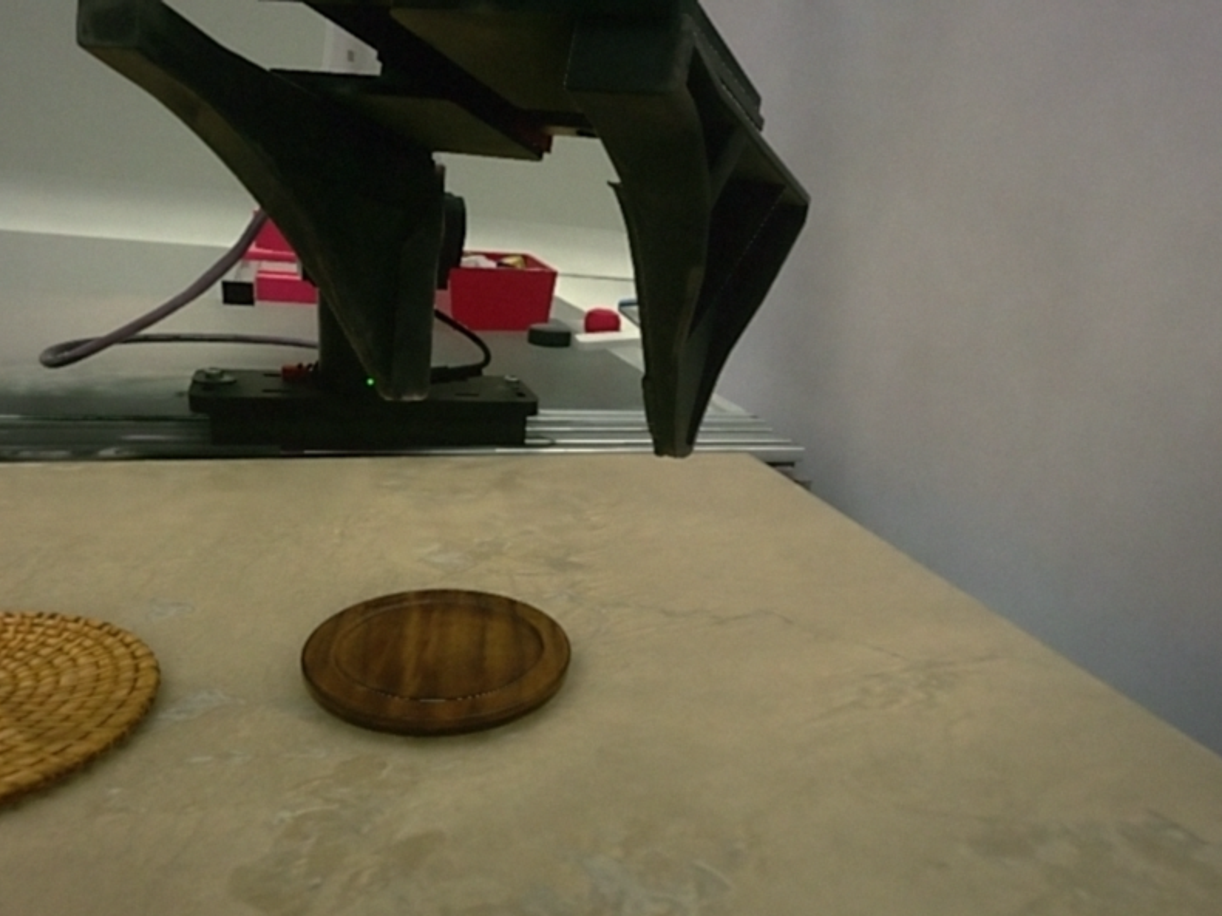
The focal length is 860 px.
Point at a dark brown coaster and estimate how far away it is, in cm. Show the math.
Location: (465, 677)
Endpoints: (300, 663), (571, 663)
Span in pixels = 571 - 300 = 271 px
Real span ≈ 8.8 cm
Distance from the camera = focal length × real span / span in pixels = 860 × 8.8 / 271 = 27.9 cm
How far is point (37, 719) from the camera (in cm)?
24.0
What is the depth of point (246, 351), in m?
0.703
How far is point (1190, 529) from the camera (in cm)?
36.1
